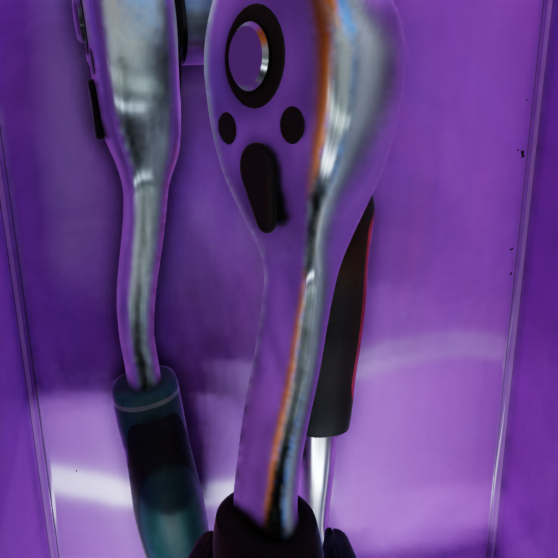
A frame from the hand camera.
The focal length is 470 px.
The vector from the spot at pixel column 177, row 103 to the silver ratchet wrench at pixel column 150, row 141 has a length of 0.9 cm.
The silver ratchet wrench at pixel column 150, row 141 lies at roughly 9.1 cm from the camera.
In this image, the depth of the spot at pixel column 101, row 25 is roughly 8.0 cm.
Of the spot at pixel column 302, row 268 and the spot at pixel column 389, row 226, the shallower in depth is the spot at pixel column 302, row 268.
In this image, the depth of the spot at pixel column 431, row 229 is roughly 13.4 cm.
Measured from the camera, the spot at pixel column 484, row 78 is 12.8 cm away.
